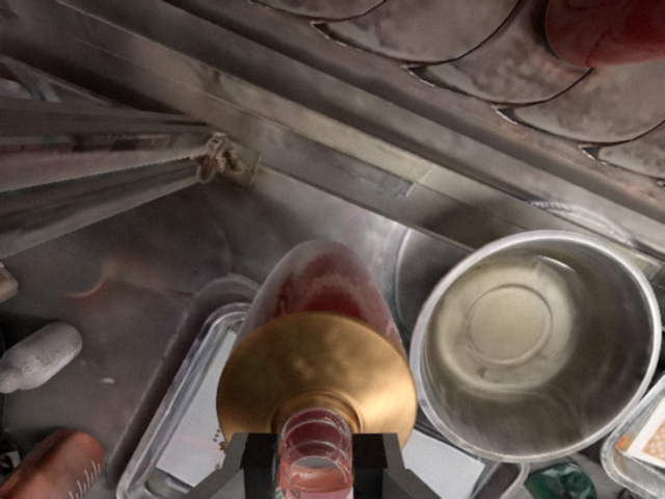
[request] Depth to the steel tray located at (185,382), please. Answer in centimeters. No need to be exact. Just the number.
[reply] 38
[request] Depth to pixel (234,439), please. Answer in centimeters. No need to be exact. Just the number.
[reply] 13
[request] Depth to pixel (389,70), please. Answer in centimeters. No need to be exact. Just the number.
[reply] 32
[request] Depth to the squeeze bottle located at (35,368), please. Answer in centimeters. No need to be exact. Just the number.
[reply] 33
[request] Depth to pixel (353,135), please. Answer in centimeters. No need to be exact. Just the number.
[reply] 37
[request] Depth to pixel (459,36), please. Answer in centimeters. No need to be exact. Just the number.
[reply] 31
